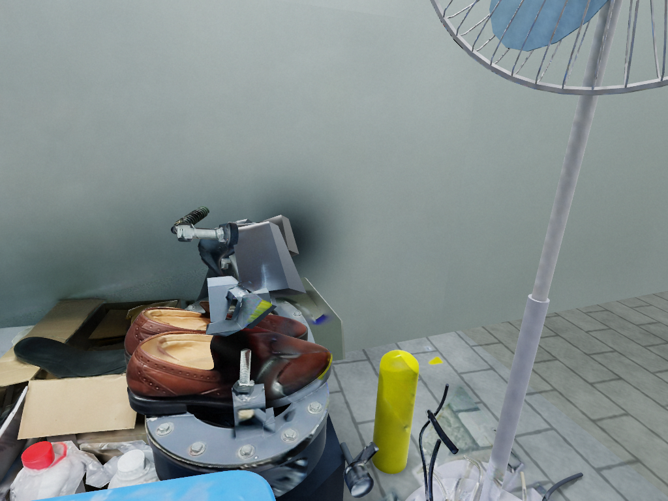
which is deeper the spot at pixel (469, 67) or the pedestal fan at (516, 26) The more distant is the spot at pixel (469, 67).
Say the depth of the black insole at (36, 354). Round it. About 71 cm.
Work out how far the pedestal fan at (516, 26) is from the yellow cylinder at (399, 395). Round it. That's roughly 66 cm.
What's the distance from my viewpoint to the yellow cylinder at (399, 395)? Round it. The yellow cylinder at (399, 395) sits about 78 cm away.
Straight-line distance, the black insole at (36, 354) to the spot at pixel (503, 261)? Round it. ~139 cm
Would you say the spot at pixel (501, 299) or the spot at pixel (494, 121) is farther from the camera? The more distant is the spot at pixel (501, 299).
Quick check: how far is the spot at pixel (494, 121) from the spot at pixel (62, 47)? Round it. Looks like 114 cm.
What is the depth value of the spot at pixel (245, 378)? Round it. 45 cm.
